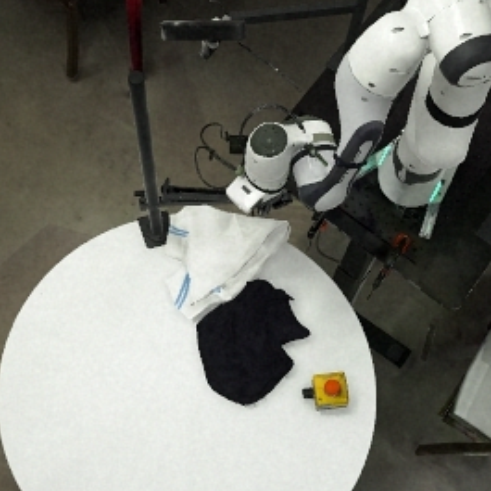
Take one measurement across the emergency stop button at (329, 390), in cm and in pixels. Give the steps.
Actual size ≈ 11.1 cm
Edges: (302, 394), (348, 388)
Size in pixels = √((348 − 302)² + (394 − 388)²) = 46 px
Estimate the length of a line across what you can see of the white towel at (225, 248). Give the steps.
Actual size ≈ 23.3 cm
Edges: (219, 303), (230, 213)
Size in pixels = √((230 − 219)² + (303 − 213)²) = 91 px
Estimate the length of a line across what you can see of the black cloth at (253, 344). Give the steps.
Actual size ≈ 23.3 cm
Edges: (216, 307), (285, 375)
Size in pixels = √((285 − 216)² + (375 − 307)²) = 97 px
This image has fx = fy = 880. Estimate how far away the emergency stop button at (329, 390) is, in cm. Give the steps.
Depth = focal length × actual size ÷ size in pixels = 880 × 11.1 ÷ 46 = 212.3 cm
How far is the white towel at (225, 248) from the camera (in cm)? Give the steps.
Depth = focal length × actual size ÷ size in pixels = 880 × 23.3 ÷ 91 = 225.3 cm
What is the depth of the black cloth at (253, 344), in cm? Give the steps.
Depth = focal length × actual size ÷ size in pixels = 880 × 23.3 ÷ 97 = 211.4 cm
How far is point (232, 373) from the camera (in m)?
2.096
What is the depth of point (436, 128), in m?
1.677
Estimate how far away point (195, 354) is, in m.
2.119
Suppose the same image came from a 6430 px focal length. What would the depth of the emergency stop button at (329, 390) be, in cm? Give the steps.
Depth = focal length × actual size ÷ size in pixels = 6430 × 11.1 ÷ 46 = 1551.6 cm
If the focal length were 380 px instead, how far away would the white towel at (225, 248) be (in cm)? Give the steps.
Depth = focal length × actual size ÷ size in pixels = 380 × 23.3 ÷ 91 = 97.3 cm
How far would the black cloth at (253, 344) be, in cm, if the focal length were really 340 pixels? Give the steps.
Depth = focal length × actual size ÷ size in pixels = 340 × 23.3 ÷ 97 = 81.7 cm
